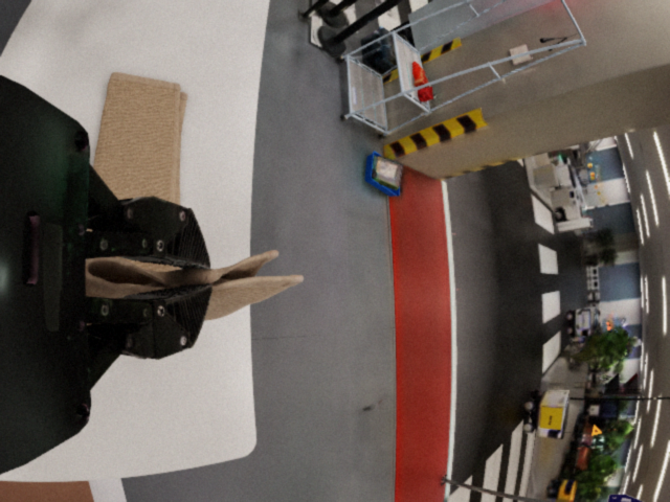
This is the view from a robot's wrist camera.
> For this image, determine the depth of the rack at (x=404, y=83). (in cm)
Roughly 182.6 centimeters.
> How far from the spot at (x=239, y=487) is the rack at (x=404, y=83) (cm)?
Roughly 239.3 centimeters.
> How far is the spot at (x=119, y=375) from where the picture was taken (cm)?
45.5 centimeters from the camera.
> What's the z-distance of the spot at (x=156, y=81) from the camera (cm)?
53.7 centimeters.
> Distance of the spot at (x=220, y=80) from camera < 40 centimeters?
no
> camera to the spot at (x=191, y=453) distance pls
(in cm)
Roughly 50.8 centimeters.
